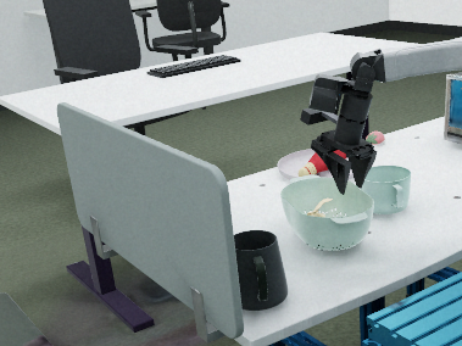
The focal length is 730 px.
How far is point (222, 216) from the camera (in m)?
1.172
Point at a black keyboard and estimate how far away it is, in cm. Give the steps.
Pixel: (196, 63)
Endpoints: (148, 75), (237, 57)
Apparent size = sqrt((237 - 148)^2 + (75 - 57)^2) = 91 px
Real size: about 36.7 cm
Distance = focal length * real size / apparent size = 730 * 36.7 / 91 = 294.4 cm
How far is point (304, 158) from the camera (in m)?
2.181
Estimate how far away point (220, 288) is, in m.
1.261
